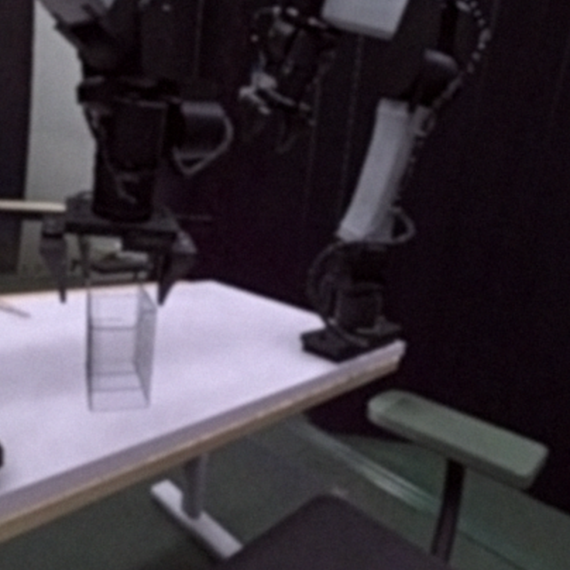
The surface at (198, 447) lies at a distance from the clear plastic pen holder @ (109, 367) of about twelve centimetres.
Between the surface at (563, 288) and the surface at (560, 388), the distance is thirty centimetres.
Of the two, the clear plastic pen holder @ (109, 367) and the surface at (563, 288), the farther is the surface at (563, 288).
